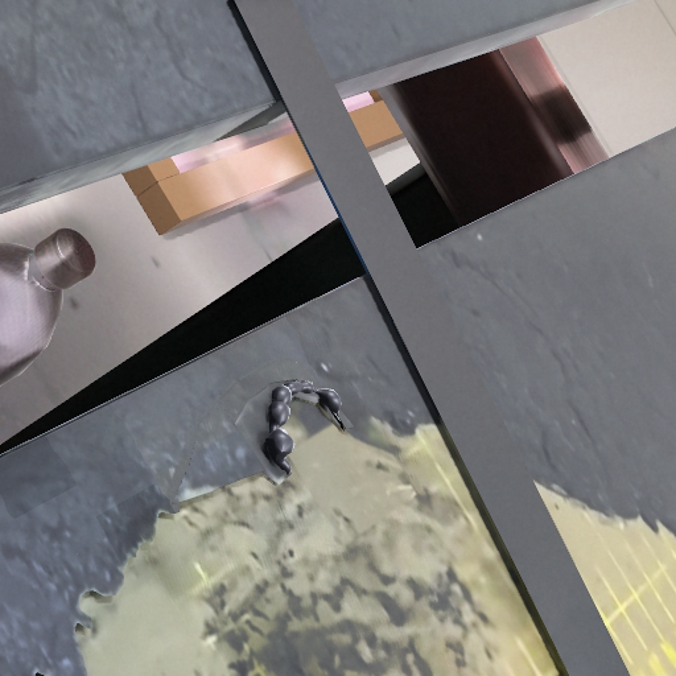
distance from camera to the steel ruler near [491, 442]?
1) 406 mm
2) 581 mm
2
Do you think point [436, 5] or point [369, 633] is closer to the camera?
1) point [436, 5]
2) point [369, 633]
2
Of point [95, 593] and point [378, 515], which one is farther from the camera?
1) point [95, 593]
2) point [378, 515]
2
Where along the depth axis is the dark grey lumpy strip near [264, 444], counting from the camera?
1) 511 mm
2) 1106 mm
1
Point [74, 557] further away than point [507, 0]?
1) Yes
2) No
2
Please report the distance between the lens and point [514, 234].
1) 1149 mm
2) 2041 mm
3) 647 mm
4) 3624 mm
3
